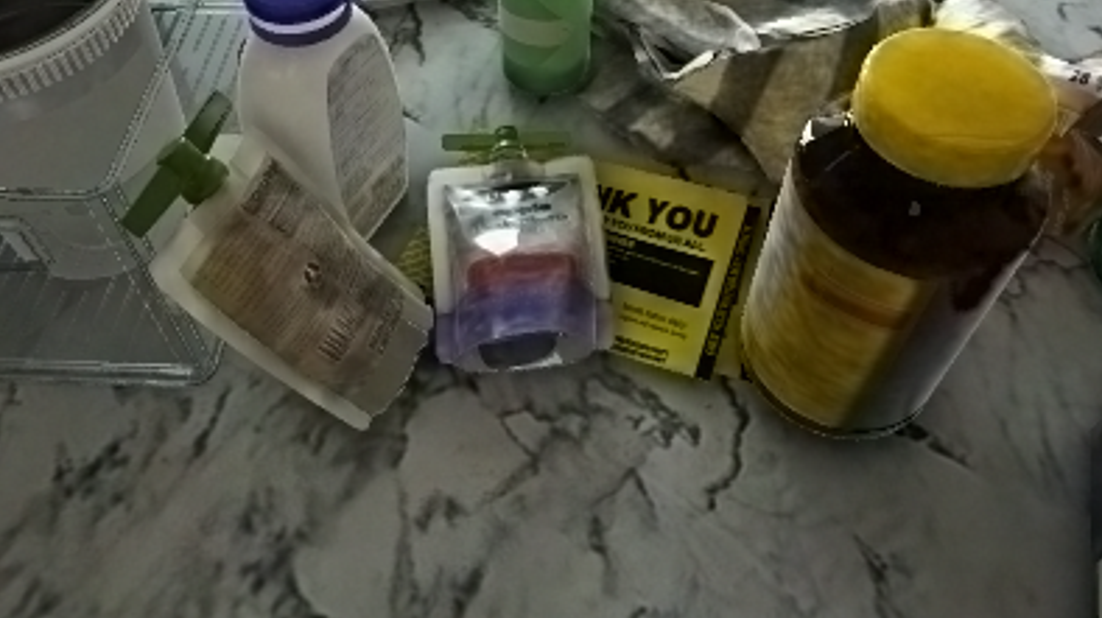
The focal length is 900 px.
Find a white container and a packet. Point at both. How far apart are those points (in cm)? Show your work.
White container: at (74, 71), depth: about 32.6 cm
Packet: at (527, 267), depth: about 38.4 cm
Gap in the image plane: about 18.0 cm
Depth gap = 38.4 - 32.6 = 5.8 cm
Distance = sqrt(gap in the image plane^2 + depth gap^2) = sqrt(18.0^2 + 5.8^2) = 18.9 cm
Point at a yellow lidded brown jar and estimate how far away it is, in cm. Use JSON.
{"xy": [890, 247], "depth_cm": 27.1}
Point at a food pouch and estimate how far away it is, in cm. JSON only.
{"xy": [328, 325], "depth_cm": 33.7}
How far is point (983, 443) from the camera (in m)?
0.362
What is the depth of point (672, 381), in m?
0.380
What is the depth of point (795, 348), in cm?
33.0
